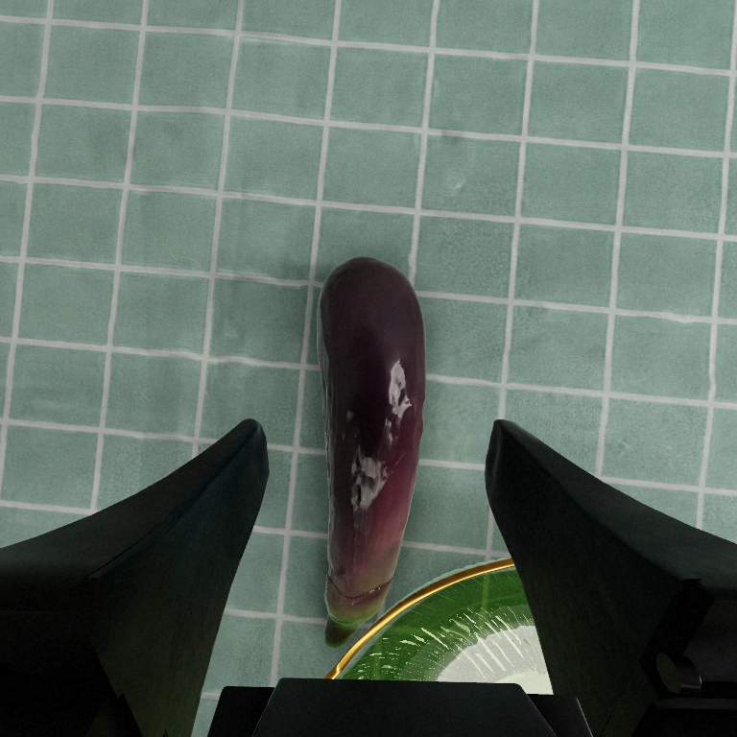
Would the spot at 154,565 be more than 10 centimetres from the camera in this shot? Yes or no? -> No
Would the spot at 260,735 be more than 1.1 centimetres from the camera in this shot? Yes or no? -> Yes
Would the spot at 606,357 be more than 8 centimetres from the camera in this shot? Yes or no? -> Yes
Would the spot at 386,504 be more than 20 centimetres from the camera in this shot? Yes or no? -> No
